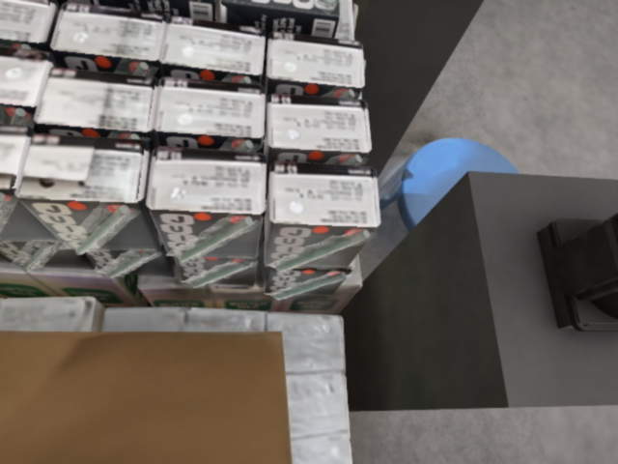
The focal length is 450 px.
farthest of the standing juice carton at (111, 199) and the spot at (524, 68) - The spot at (524, 68)
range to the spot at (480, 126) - 1508 mm
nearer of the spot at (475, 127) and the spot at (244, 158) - The spot at (244, 158)
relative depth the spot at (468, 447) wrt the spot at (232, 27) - 931 mm
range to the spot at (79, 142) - 193 mm
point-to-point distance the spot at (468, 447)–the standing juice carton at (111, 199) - 1228 mm
